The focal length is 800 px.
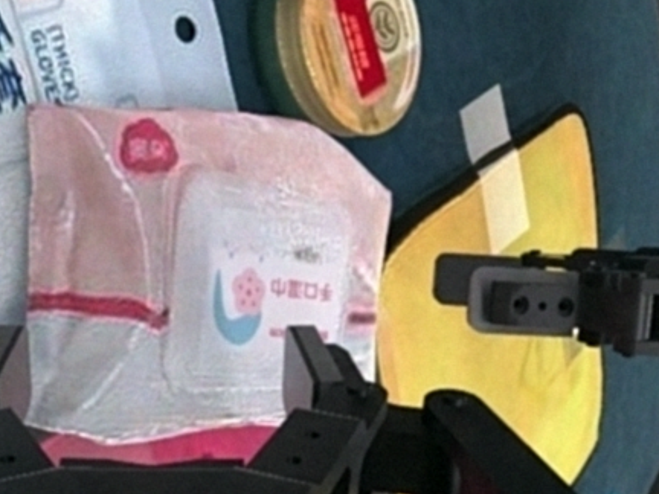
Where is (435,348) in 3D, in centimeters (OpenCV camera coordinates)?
(5.4, 5.1, 40.1)

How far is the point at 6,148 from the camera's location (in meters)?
0.20

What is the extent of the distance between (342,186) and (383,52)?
65 millimetres

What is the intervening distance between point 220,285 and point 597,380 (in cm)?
46.3

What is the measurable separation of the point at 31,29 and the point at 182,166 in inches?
2.24

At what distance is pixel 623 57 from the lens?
62.7 cm

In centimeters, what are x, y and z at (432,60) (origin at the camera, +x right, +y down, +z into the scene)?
(5.2, -9.1, 38.5)

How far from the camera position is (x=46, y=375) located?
20.0 centimetres

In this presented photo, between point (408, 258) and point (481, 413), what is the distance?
0.22m

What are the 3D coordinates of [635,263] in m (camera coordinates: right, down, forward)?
(0.110, 0.006, 0.273)

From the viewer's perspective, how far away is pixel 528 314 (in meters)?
0.26

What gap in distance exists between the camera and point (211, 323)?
0.23 meters

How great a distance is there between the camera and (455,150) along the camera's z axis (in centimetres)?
40.7

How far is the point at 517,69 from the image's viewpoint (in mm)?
462

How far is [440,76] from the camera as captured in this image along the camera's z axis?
391mm

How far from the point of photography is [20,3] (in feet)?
0.65

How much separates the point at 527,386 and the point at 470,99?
0.19 meters

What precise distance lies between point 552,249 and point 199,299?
0.34 metres
